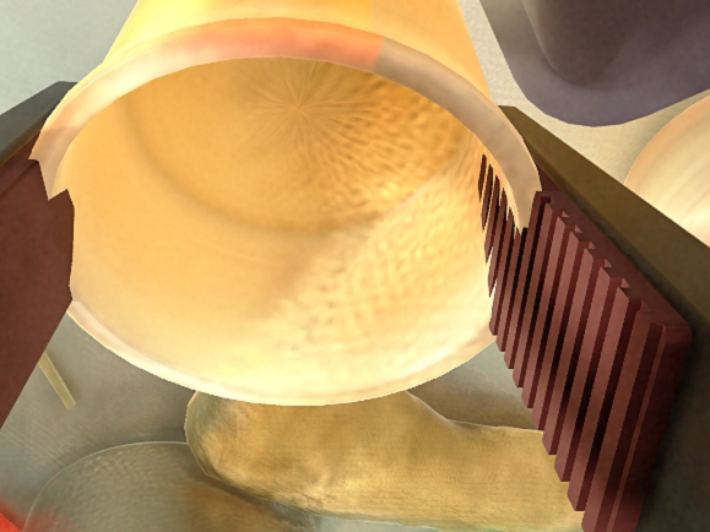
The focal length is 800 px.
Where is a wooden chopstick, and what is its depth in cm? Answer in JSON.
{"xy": [64, 391], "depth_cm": 38.8}
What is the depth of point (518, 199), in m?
0.09
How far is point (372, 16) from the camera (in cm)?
8.3
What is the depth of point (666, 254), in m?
0.07
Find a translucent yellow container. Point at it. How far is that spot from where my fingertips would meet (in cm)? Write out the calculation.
Where the fingertips would meet: at (286, 167), depth ≈ 12.5 cm
Translucent yellow container: at (302, 211), depth ≈ 13.2 cm
Ahead = object depth - fingertip depth = 13.2 - 12.5 = 0.7 cm
Right of the fingertips ≈ 0.2 cm
Down from the fingertips ≈ 0.6 cm
Straight-line distance = √(ahead² + right² + down²) = √(0.7² + 0.2² + 0.6²) = 0.9 cm
